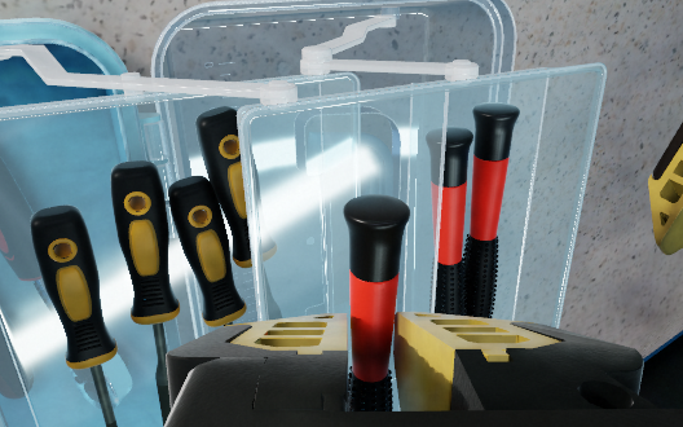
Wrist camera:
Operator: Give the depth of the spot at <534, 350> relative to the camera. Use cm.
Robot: 7.4 centimeters
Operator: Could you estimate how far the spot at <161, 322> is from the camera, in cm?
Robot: 19.3 centimeters
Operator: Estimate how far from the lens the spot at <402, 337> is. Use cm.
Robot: 12.2 centimeters
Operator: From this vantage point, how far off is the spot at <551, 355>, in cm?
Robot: 7.3 centimeters
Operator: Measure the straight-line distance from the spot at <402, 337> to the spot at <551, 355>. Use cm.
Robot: 5.2 centimeters
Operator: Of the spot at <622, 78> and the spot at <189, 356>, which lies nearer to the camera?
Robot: the spot at <189, 356>
